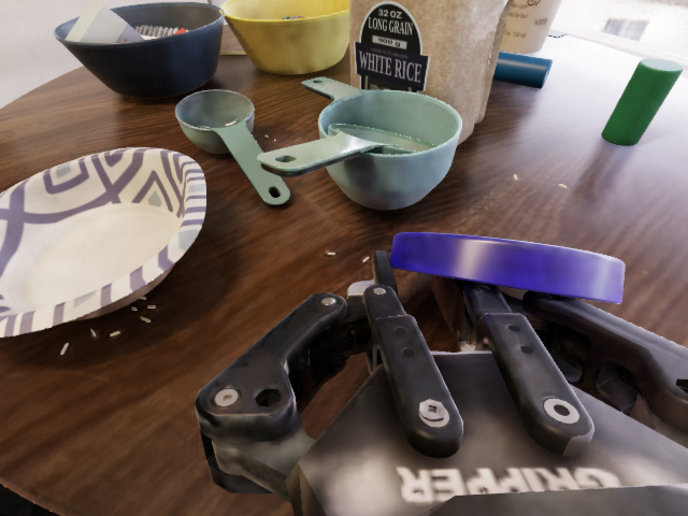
Who's closer to the camera, the blue cylinder at x=538, y=72 or the blue lid at x=549, y=278?
1: the blue lid
2: the blue cylinder
1
As seen in the photo, which lies farther from the camera: the dark bowl at x=203, y=37 or the green cylinder at x=644, y=81?
1: the dark bowl
2: the green cylinder
1
If I'm looking through this camera, how far away is the teal container at x=432, y=120?
1: 25.6cm
2: 17.0cm
1
